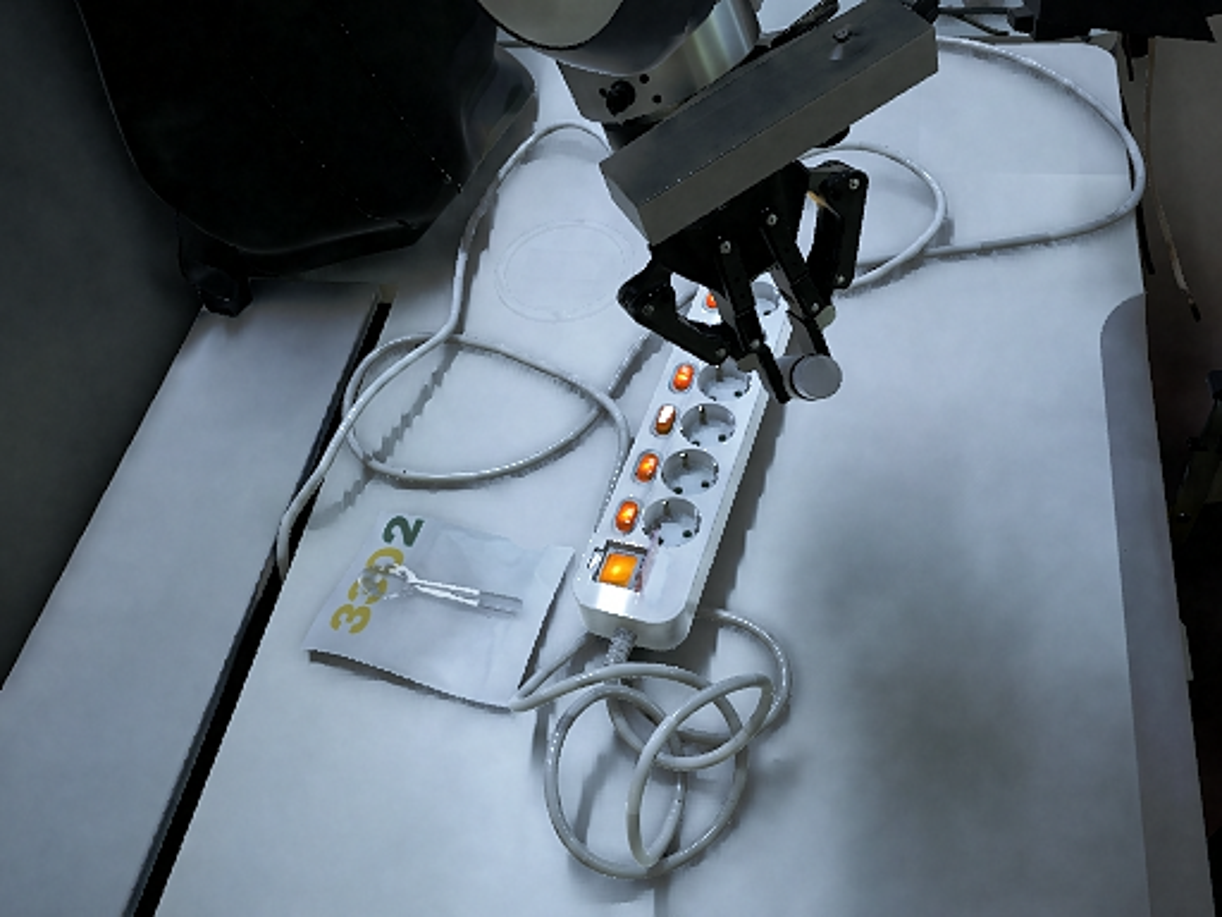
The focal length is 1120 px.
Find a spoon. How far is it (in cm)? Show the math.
Location: (485, 598)
Edge pixels: (358, 577), (517, 597)
Apparent size = sqrt((517 - 358)^2 + (597 - 577)^2) = 160 px
Physical size ≈ 11.4 cm
Distance = focal length * physical size / apparent size = 1120 * 11.4 / 160 = 79.8 cm
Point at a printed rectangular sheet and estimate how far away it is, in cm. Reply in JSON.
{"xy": [461, 665], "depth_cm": 72.6}
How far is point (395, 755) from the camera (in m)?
0.704
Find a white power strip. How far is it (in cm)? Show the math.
Location: (669, 555)
Edge pixels: (613, 491), (723, 529)
Apparent size = sqrt((723 - 613)^2 + (529 - 491)^2) = 116 px
Physical size ≈ 7.7 cm
Distance = focal length * physical size / apparent size = 1120 * 7.7 / 116 = 74.3 cm
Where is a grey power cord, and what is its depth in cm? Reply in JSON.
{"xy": [652, 748], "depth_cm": 58.2}
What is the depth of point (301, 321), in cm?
94.4
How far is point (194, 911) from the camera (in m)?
0.663
